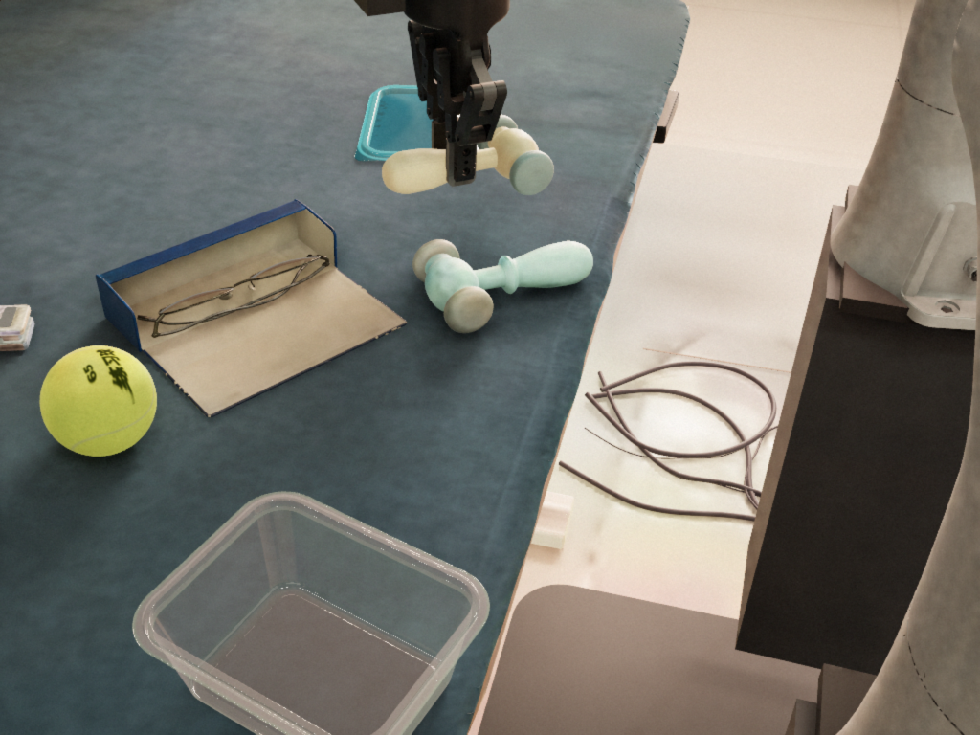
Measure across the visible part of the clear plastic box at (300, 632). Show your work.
True span ≈ 11.0 cm
Opposite edges: (245, 727), (365, 524)
Apparent span = √((365 - 245)² + (727 - 524)²) = 236 px
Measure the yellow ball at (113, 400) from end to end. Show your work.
True span ≈ 6.5 cm
Opposite edges: (40, 400), (156, 400)
Apparent span = 156 - 40 = 116 px
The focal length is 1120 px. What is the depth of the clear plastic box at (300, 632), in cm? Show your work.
Distance from the camera = focal length · true span / apparent span = 1120 · 11.0 / 236 = 52.2 cm
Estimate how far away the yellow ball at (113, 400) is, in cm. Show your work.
Distance from the camera = focal length · true span / apparent span = 1120 · 6.5 / 116 = 62.8 cm
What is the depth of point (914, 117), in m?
0.76
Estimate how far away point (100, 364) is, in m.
0.65
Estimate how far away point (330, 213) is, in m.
0.90
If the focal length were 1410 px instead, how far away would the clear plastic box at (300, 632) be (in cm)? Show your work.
Distance from the camera = focal length · true span / apparent span = 1410 · 11.0 / 236 = 65.7 cm
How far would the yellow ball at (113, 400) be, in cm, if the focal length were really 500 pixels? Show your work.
Distance from the camera = focal length · true span / apparent span = 500 · 6.5 / 116 = 28.0 cm
